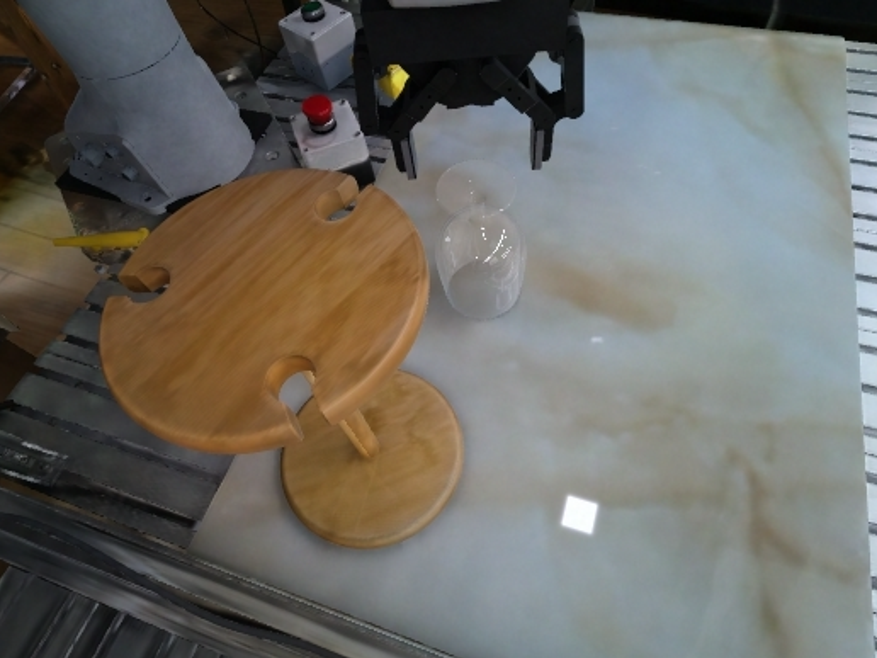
Is the width of the clear wine glass at (468,249) above 0.04m? Yes or no? yes
the clear wine glass at (468,249) vs the small white button box at (315,51), which is further away Looks like the small white button box.
Okay, and how long is the clear wine glass at (468,249)? [m] It comes to about 0.149m.
